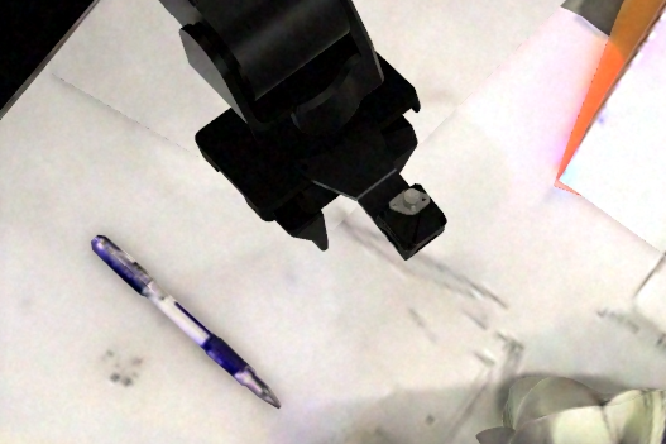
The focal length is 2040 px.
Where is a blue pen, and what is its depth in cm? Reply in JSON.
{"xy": [148, 289], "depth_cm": 123.0}
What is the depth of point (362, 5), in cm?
128.0
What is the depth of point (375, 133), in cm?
102.8
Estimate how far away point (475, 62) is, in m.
1.281
